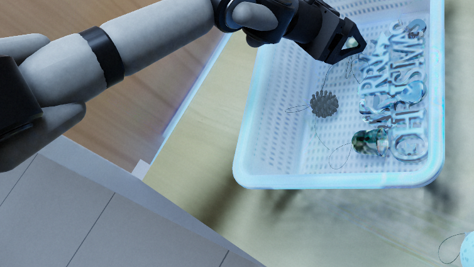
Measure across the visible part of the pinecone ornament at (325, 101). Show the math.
Physical span ≈ 3.7 cm
Endpoints: (314, 113), (332, 95)
Span in the image = √((332 - 314)² + (113 - 95)²) = 25 px
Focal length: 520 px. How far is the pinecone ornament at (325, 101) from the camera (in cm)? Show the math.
Depth = focal length × physical span / span in the image = 520 × 3.7 / 25 = 77.0 cm
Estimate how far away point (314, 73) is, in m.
0.823
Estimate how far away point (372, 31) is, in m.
0.811
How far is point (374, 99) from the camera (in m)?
0.736
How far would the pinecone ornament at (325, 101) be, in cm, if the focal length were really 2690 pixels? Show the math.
Depth = focal length × physical span / span in the image = 2690 × 3.7 / 25 = 398.1 cm
